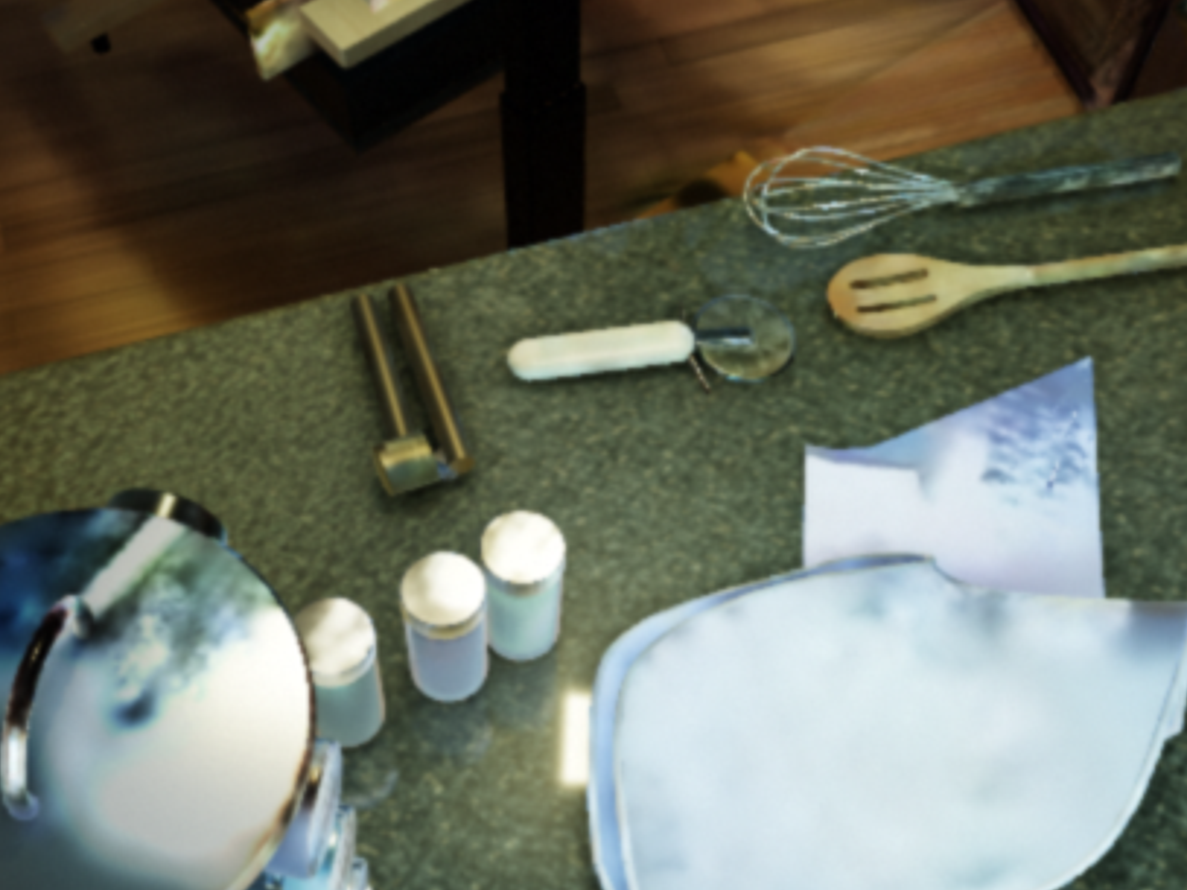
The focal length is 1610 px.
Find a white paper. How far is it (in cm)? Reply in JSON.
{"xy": [963, 471], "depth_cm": 91.5}
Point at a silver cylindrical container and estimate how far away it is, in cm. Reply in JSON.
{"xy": [138, 652], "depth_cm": 51.9}
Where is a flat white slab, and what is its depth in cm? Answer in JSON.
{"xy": [905, 786], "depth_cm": 80.0}
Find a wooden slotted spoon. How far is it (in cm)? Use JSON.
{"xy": [952, 281], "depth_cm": 97.1}
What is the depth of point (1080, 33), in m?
2.133
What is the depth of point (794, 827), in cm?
79.6
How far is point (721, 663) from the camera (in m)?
0.851
